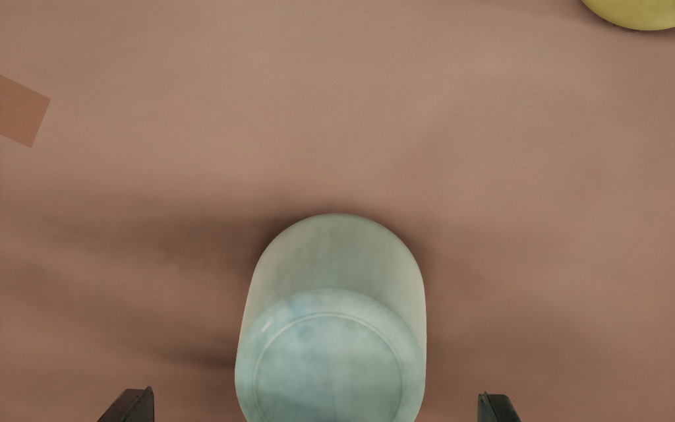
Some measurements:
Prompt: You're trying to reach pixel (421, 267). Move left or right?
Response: right

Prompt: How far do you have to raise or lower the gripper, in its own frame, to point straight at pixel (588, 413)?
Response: down by 0.047 meters

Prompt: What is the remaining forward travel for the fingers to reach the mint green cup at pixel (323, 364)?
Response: around 0.006 meters

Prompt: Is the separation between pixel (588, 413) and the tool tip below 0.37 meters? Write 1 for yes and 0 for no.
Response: 1

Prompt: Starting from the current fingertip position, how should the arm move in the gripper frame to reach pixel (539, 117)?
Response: right by 0.085 meters, then up by 0.084 meters, then forward by 0.089 meters

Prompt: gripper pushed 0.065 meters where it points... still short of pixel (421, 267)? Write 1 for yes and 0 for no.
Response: 1

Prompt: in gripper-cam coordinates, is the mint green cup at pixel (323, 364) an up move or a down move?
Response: up

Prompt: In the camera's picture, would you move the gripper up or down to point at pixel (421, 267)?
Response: up

